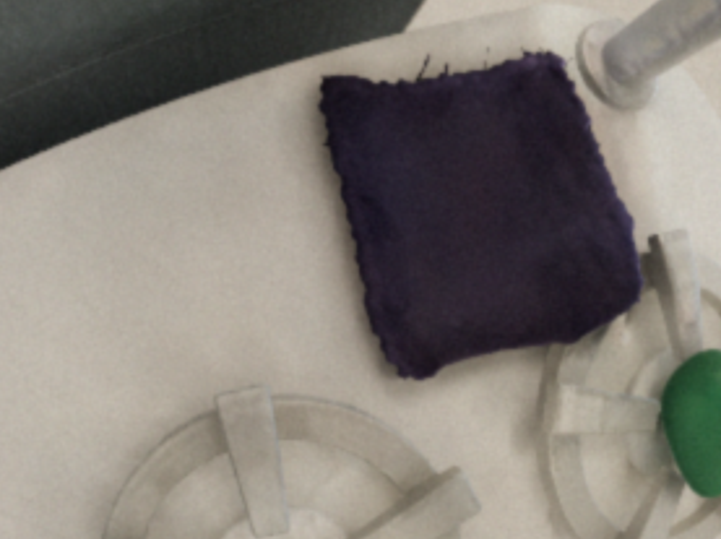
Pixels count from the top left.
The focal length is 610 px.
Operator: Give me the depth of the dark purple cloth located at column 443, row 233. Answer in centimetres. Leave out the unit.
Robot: 21.0
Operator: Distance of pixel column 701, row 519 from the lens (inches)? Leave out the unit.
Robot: 8.8
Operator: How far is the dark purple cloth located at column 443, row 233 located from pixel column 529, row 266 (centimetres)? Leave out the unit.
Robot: 3.3
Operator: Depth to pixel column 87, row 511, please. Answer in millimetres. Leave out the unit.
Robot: 185
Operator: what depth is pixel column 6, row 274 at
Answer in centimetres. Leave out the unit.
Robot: 18.8
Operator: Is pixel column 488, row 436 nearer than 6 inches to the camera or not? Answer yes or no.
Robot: no
